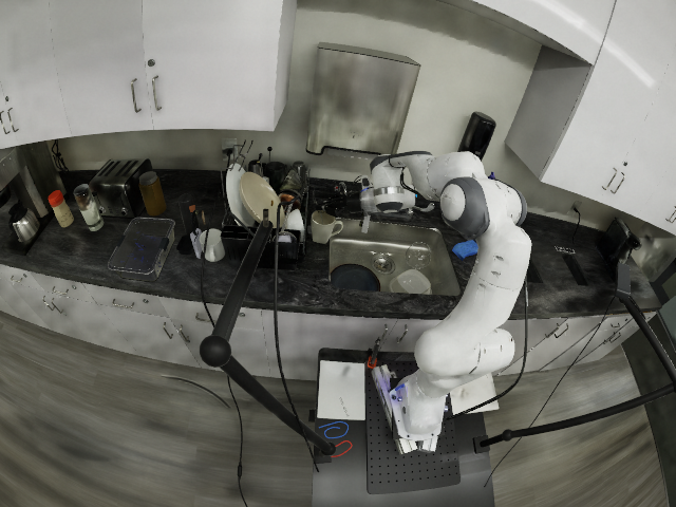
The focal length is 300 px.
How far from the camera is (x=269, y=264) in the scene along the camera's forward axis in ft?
3.303

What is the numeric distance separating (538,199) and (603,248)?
28.93 inches

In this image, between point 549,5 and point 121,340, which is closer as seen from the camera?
point 549,5

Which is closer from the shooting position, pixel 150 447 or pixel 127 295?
pixel 127 295

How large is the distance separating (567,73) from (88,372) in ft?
9.360

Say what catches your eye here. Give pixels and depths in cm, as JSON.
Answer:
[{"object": "wall cupboard door", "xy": [97, 38], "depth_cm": 50.8}, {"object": "cabinet door", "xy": [142, 337], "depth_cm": 120.6}, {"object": "kitchen drawer", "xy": [23, 275], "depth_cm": 86.2}]

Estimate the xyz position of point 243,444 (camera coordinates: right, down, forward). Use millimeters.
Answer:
(-499, 1006, 1290)

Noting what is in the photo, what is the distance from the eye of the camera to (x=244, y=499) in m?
1.081

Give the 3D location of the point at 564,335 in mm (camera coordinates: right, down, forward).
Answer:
(1264, 457, 1278)

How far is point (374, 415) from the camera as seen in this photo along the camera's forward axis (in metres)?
0.833

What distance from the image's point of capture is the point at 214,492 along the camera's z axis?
1070mm

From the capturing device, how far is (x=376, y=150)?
3.258 ft

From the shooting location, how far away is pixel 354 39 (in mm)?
865

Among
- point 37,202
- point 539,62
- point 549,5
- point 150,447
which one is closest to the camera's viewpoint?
point 549,5

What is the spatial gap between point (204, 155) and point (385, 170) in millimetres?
832

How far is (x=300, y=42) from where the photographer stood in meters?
0.870

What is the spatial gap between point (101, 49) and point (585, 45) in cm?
148.1

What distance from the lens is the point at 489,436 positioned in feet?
4.734
